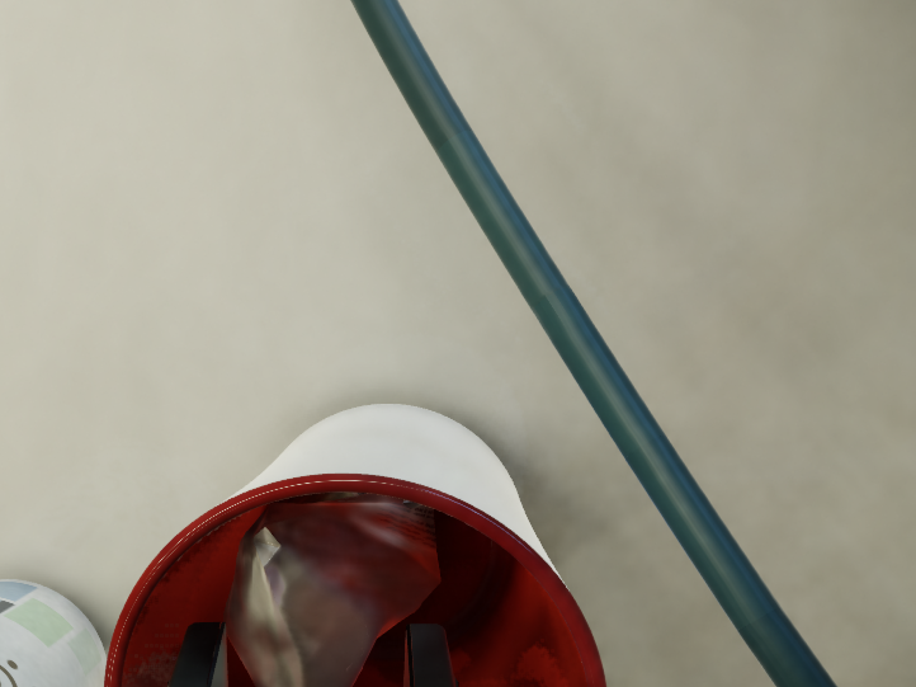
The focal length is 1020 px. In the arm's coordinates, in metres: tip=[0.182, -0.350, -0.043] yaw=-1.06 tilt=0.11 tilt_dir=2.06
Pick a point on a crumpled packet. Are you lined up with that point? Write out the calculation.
Crumpled packet: pixel (286, 639)
Where the gripper would land: (329, 643)
Gap right in the picture ~ -0.008 m
Gap up in the picture ~ 0.004 m
Picture right, in the arm's axes = (cos(yaw), sin(yaw)) = (cos(-1.06), sin(-1.06)) = (0.489, -0.872)
Picture up, in the arm's axes = (-sin(yaw), cos(yaw)) = (0.872, 0.489)
Move = gap right * picture right + gap up * picture up = -0.008 * (0.489, -0.872) + 0.004 * (0.872, 0.489) = (0.000, 0.009) m
New position = tip + move = (0.182, -0.350) + (0.000, 0.009) = (0.182, -0.341) m
Length of the move = sqrt(0.000**2 + 0.009**2) = 0.009 m
Lined up (within 0.02 m)? 0.009 < 0.02, so yes
